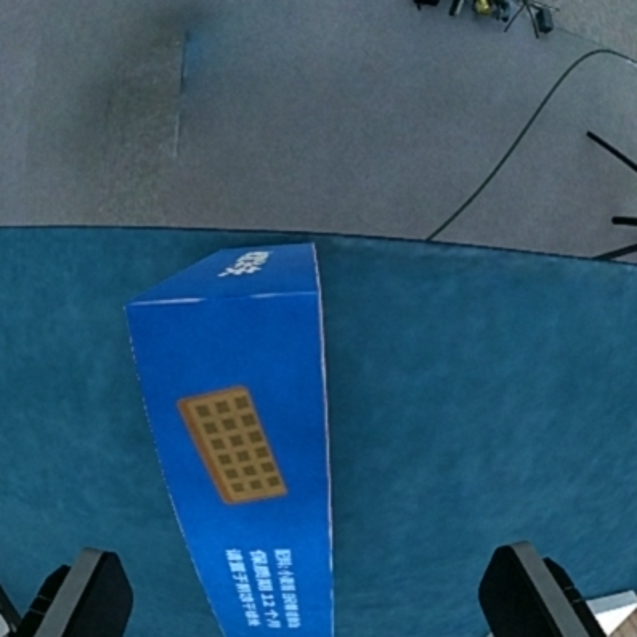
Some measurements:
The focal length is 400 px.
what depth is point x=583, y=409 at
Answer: approx. 0.199m
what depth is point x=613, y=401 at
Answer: approx. 0.199m
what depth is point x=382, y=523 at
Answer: approx. 0.214m
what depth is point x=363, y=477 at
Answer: approx. 0.204m
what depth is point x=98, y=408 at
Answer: approx. 0.191m
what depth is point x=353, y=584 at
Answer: approx. 0.230m
